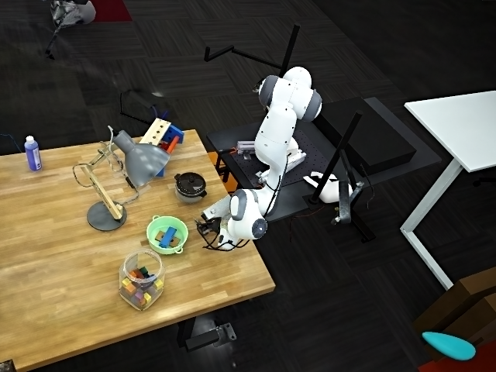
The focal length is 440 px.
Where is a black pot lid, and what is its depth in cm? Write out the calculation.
Location: (183, 183)
Endpoints: (176, 183), (205, 183)
Apparent size = 205 - 176 = 29 px
Actual size ≈ 12.4 cm
Distance = focal length * actual size / apparent size = 440 * 12.4 / 29 = 188.1 cm
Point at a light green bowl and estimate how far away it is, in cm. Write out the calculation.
Location: (163, 224)
Endpoints: (146, 233), (187, 236)
Apparent size = sqrt((187 - 146)^2 + (236 - 233)^2) = 41 px
Actual size ≈ 15.4 cm
Distance = focal length * actual size / apparent size = 440 * 15.4 / 41 = 165.3 cm
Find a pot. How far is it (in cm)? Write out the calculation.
Location: (188, 199)
Endpoints: (176, 192), (201, 197)
Apparent size = sqrt((201 - 176)^2 + (197 - 192)^2) = 25 px
Actual size ≈ 10.8 cm
Distance = focal length * actual size / apparent size = 440 * 10.8 / 25 = 190.1 cm
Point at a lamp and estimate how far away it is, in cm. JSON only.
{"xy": [150, 160], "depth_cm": 134.1}
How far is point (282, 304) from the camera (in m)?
2.488
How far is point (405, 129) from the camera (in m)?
2.574
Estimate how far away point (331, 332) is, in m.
2.432
